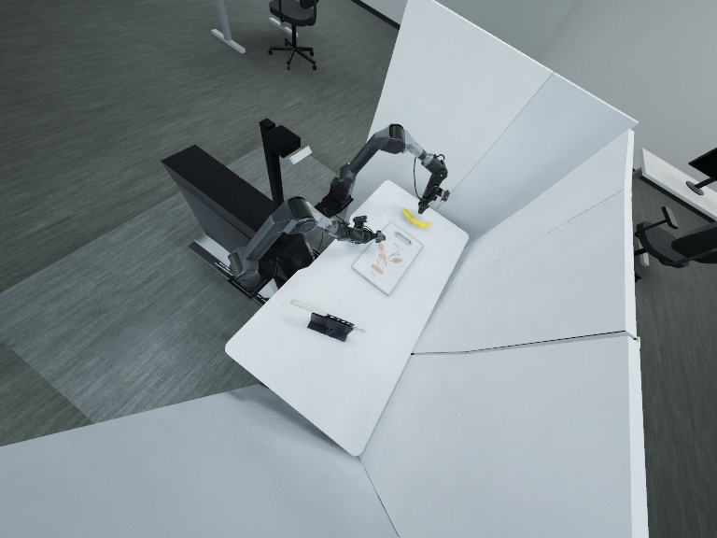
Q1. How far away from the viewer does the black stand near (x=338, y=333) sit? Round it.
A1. It's 86 centimeters away.

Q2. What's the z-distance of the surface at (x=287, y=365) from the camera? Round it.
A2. 78 centimeters.

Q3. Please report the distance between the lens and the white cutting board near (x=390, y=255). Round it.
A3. Roughly 107 centimeters.

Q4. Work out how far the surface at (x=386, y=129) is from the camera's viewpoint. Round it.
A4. 82 centimeters from the camera.

